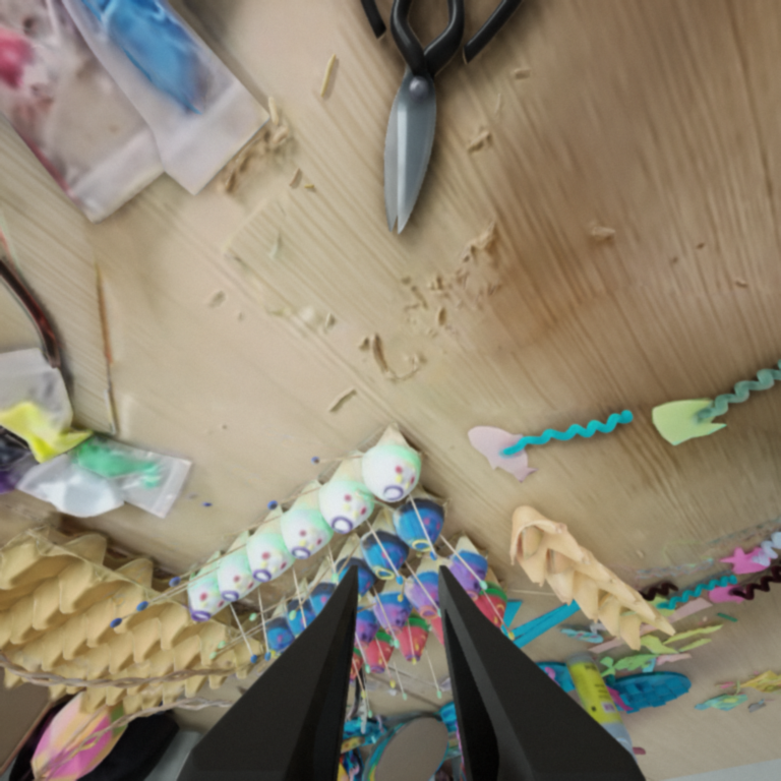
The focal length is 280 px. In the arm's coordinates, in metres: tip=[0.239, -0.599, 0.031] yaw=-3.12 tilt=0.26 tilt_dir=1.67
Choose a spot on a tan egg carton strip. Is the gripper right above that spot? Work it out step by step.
Tan egg carton strip: at (592, 585)
Where the gripper would land: (392, 441)
Error right in the picture ≈ 0.206 m
Error up in the picture ≈ -0.182 m
Picture right, in the arm's axes = (cos(yaw), sin(yaw)) = (cos(-3.12), sin(-3.12)) = (-1.000, -0.022)
Picture up, in the arm's axes = (-sin(yaw), cos(yaw)) = (0.022, -1.000)
Move = error right · picture right + error up · picture up = 0.206 · (-1.000, -0.022) + (-0.182) · (0.022, -1.000) = (-0.210, 0.177) m
Target = tip + move = (0.239, -0.599) + (-0.210, 0.177) = (0.029, -0.422) m
Distance to move = √((-0.210)² + 0.177²) = 0.275 m
Lined up (within 0.02 m)? 0.275 ≥ 0.02, so no
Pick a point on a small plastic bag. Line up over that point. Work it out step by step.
Small plastic bag: at (111, 459)
Where the gripper would land: (392, 441)
Error right in the picture ≈ -0.214 m
Error up in the picture ≈ -0.016 m
Picture right, in the arm's axes = (cos(yaw), sin(yaw)) = (cos(-3.12), sin(-3.12)) = (-1.000, -0.022)
Picture up, in the arm's axes = (-sin(yaw), cos(yaw)) = (0.022, -1.000)
Move = error right · picture right + error up · picture up = -0.214 · (-1.000, -0.022) + (-0.016) · (0.022, -1.000) = (0.214, 0.021) m
Target = tip + move = (0.239, -0.599) + (0.214, 0.021) = (0.453, -0.578) m
Distance to move = √(0.214² + 0.021²) = 0.215 m
Lined up to begin with (within 0.02 m)? 0.215 ≥ 0.02, so no
